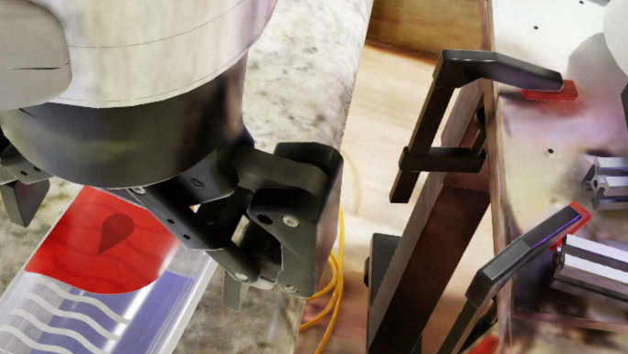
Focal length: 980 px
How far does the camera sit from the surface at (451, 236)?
43.0 inches
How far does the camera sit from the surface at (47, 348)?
13.8 inches
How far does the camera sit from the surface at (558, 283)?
22.8 inches
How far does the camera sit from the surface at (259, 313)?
17.7 inches
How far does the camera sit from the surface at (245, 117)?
20.5 inches
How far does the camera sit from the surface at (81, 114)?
9.5 inches
